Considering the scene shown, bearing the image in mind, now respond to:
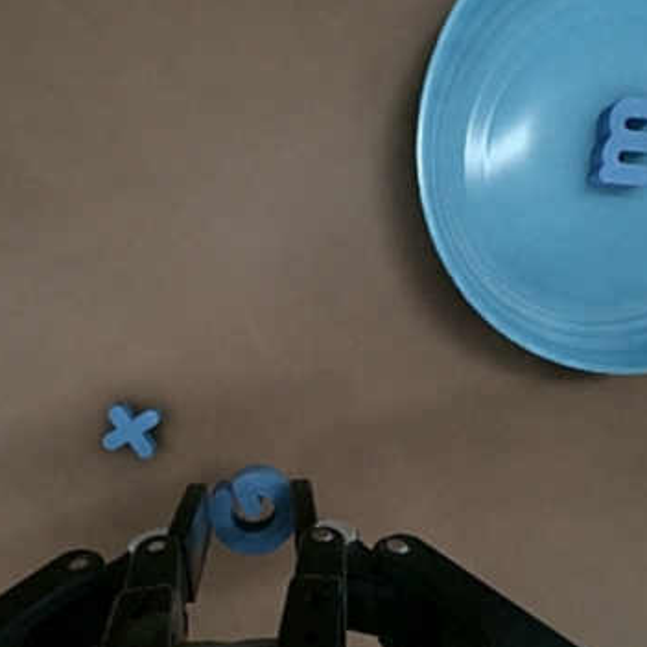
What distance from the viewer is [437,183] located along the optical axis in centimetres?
21.0

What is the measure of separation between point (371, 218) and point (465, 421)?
113 mm

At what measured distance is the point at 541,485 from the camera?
0.24 m

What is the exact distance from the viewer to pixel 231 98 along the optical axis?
0.20 meters

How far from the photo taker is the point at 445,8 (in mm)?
217

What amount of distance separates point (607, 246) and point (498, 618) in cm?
19.8

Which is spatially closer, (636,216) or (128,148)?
(128,148)

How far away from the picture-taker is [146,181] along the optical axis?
19.9cm

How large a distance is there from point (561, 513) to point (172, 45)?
30.2 centimetres

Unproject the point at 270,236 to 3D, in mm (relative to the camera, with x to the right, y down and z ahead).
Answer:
(-29, -39, 209)

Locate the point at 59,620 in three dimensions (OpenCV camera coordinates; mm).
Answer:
(-65, 73, 90)

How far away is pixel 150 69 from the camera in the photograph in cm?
19.8

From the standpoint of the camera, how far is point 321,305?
0.21 metres

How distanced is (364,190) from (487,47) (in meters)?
0.08

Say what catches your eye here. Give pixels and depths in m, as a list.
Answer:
- round blue letter [223, 522]: 0.145 m

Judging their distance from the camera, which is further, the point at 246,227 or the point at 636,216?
the point at 636,216

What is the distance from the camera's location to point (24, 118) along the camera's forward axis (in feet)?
0.62
